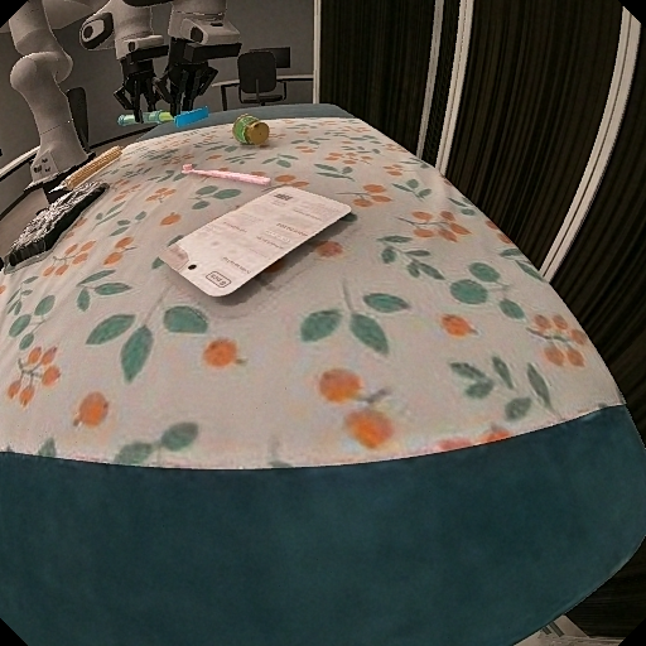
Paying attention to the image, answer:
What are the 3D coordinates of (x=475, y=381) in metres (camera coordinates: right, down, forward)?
(0.097, 0.038, 0.174)

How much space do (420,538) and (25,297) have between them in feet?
1.390

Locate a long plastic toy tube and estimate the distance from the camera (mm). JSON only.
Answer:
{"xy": [163, 117], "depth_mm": 458}

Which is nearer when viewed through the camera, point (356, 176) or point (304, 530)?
point (304, 530)

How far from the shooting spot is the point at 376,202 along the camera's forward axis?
13.07 inches

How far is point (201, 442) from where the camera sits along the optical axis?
14.6cm

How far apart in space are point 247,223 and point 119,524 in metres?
0.259

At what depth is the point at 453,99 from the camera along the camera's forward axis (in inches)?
27.16

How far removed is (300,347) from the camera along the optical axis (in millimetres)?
191

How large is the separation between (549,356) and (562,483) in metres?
0.100

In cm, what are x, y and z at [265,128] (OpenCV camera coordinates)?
(-11.1, -37.5, 49.0)

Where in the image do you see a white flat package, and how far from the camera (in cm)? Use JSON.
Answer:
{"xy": [218, 270], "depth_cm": 22.1}

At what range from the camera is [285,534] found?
11.8 cm

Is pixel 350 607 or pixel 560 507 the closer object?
pixel 350 607

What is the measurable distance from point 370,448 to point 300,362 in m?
0.067

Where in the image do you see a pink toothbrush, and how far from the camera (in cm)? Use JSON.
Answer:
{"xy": [191, 169], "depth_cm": 41.0}

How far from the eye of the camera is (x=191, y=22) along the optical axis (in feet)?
0.811

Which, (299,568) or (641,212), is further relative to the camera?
(641,212)

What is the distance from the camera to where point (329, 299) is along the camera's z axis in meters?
0.220

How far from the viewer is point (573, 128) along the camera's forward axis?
1.241 feet
